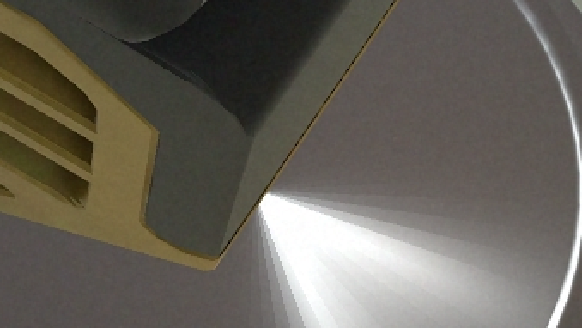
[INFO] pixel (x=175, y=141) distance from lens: 19.2 cm
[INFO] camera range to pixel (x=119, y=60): 18.2 cm
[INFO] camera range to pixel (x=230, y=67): 18.0 cm
